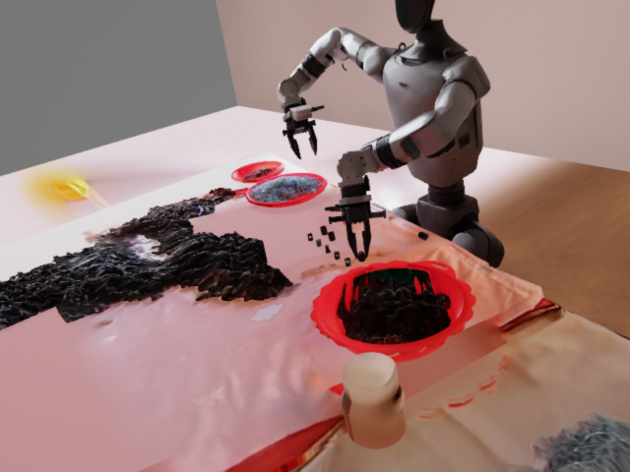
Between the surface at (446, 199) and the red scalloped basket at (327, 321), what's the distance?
~0.57 m
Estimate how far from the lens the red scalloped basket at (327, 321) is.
Close to 0.86 m.
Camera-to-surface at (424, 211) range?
1.34 m, roughly.
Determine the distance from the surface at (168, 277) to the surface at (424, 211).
Roughly 0.62 m in a straight line.
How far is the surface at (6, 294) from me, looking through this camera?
Approximately 1.19 m.
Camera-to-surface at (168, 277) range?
1.17 m.
